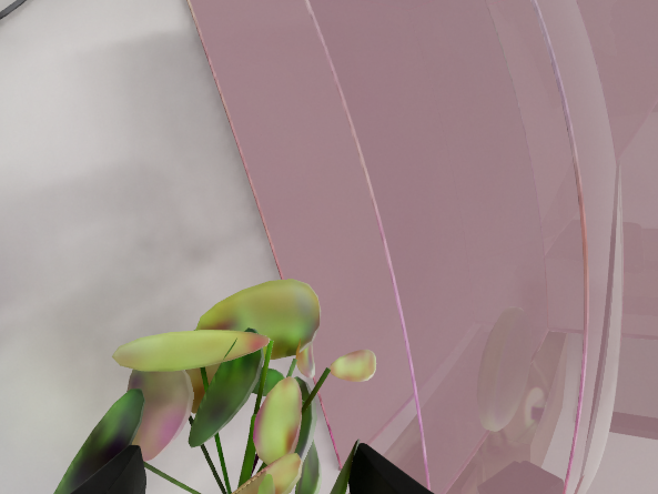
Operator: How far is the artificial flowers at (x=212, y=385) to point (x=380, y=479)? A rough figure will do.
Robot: Somewhere around 2 inches.
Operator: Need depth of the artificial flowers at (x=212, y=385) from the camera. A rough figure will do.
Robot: 4 inches or so.
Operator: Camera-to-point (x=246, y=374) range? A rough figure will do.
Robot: Maybe 4 inches.
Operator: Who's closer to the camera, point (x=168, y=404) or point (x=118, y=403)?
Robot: Going with point (x=118, y=403).
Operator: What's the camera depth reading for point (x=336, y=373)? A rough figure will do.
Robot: Point (x=336, y=373) sits about 4 inches away.
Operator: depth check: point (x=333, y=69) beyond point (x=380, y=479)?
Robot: yes
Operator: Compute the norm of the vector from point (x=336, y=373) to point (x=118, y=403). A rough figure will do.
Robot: I get 2 inches.
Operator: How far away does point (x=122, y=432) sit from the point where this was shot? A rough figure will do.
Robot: Depth: 3 inches.
